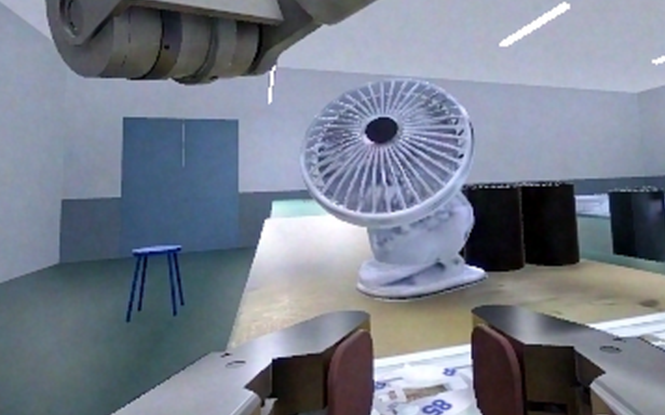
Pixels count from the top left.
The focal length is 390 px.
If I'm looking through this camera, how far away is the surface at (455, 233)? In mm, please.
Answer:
314 mm.
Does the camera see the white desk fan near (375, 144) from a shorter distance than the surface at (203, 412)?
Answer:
Nope.
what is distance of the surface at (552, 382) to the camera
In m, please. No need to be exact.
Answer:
0.10 m.
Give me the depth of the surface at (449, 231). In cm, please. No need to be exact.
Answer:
31 cm.
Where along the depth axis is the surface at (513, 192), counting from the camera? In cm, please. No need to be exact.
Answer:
35 cm.
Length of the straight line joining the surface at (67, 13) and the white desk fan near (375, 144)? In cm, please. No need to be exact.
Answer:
23 cm.
